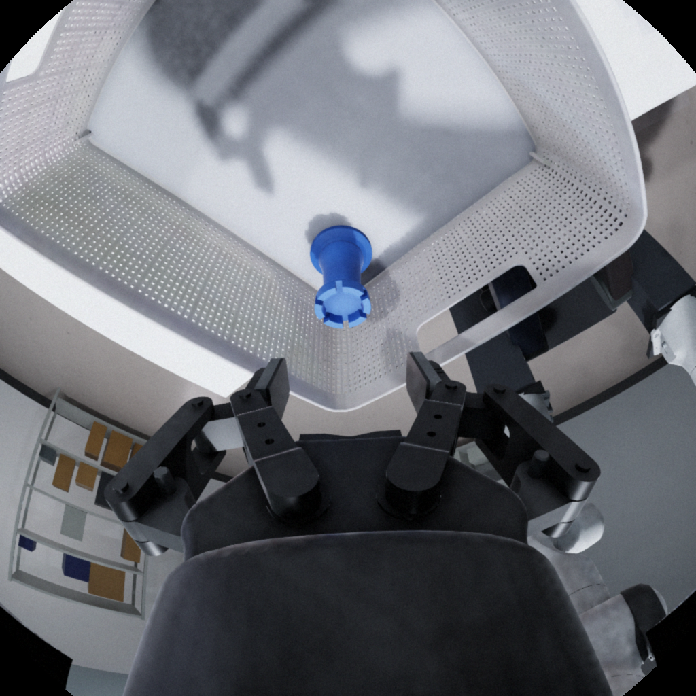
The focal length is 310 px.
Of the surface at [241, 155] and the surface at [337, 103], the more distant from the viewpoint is the surface at [241, 155].
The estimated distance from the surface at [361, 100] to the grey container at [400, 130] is 3.8 centimetres.
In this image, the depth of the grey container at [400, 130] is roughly 18.7 centimetres.
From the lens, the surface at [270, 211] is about 23.7 centimetres away.
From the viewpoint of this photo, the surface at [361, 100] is 16.9 centimetres away.
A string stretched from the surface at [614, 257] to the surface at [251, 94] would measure 26.6 centimetres.
